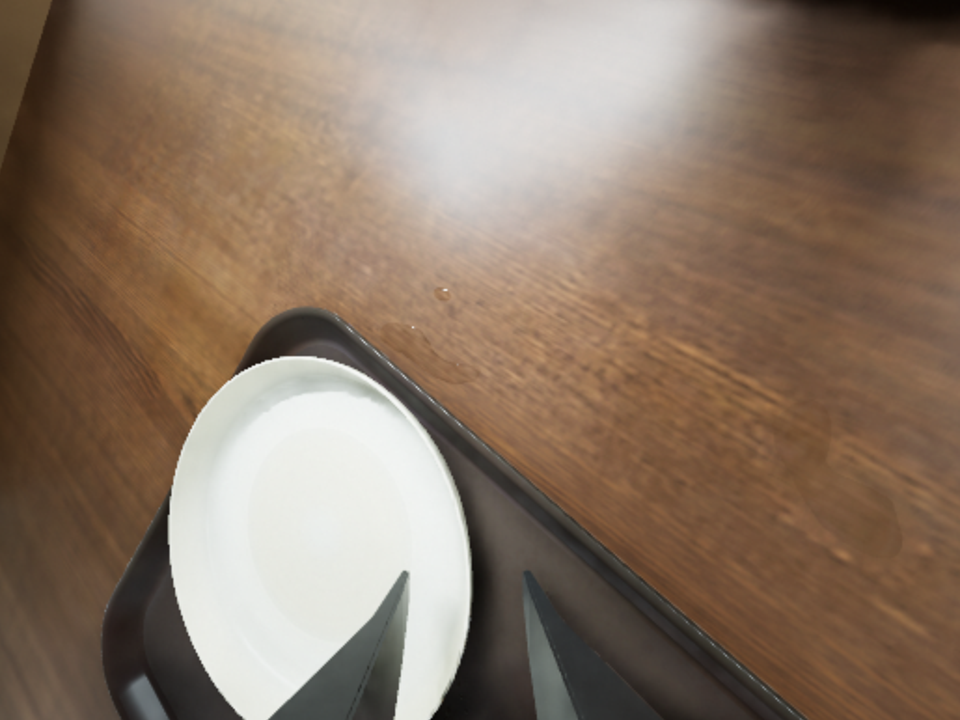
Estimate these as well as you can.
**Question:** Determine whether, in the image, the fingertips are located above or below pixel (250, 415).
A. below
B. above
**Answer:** A.

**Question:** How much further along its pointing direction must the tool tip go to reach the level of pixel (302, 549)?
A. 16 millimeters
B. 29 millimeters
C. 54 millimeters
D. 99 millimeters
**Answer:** C.

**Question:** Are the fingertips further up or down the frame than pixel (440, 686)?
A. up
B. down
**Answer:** A.

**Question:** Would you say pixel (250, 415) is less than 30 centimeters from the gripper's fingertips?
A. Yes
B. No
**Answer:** A.

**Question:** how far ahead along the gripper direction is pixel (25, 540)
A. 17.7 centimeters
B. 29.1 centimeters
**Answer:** A.

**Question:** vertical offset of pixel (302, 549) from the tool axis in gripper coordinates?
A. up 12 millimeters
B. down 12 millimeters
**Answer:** B.

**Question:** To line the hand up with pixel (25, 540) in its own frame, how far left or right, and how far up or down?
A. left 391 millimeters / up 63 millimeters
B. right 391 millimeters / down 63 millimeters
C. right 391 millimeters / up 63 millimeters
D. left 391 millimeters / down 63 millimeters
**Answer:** D.

